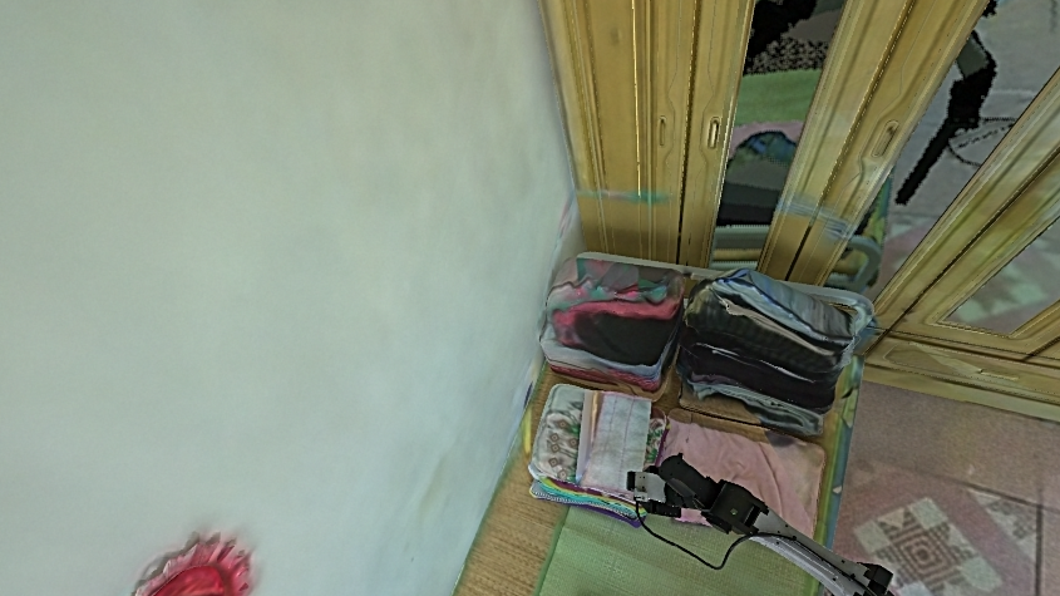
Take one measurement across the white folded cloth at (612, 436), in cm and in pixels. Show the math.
Real span ≈ 25.7 cm
Edge pixels: (606, 490), (618, 392)
Span in the image = √((618 − 606)² + (490 − 392)²) = 99 px
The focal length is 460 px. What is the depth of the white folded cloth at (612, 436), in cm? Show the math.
Distance from the camera = focal length × real span / span in the image = 460 × 25.7 / 99 = 119.4 cm
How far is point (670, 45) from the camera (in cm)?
87.8
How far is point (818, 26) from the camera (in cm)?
75.7
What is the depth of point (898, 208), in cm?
99.1
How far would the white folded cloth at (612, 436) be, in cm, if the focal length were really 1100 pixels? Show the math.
Distance from the camera = focal length × real span / span in the image = 1100 × 25.7 / 99 = 285.6 cm
